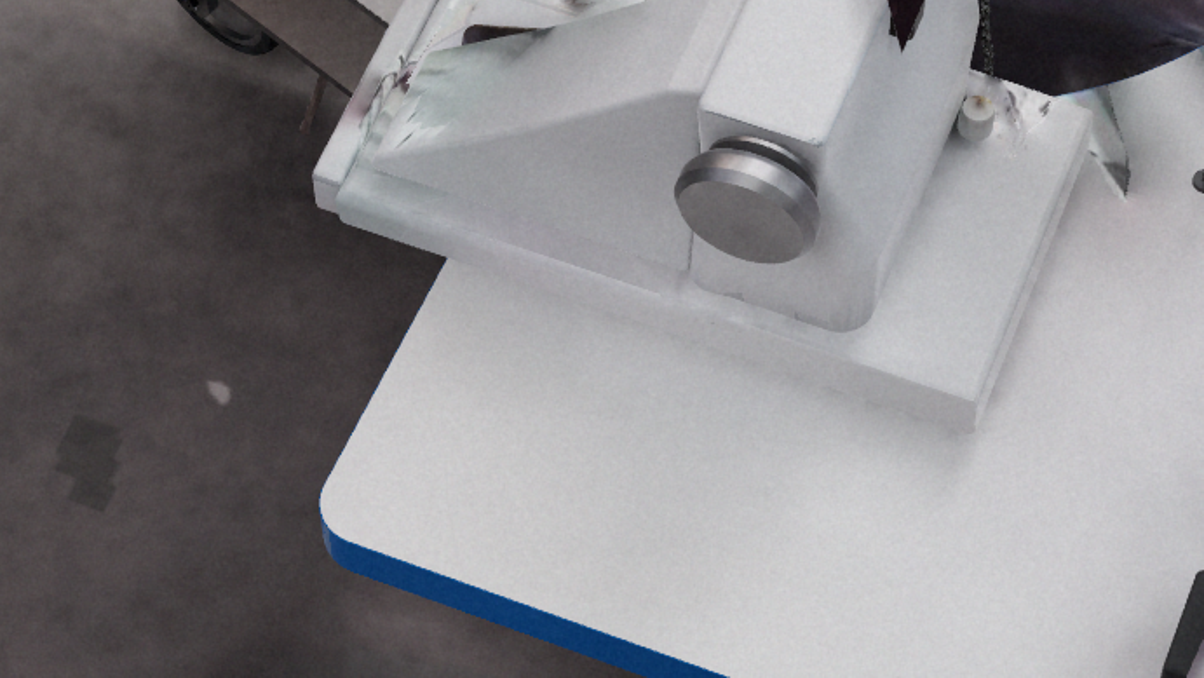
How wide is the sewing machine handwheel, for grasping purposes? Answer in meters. 0.08 metres.
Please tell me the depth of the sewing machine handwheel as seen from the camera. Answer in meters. 2.18 metres.
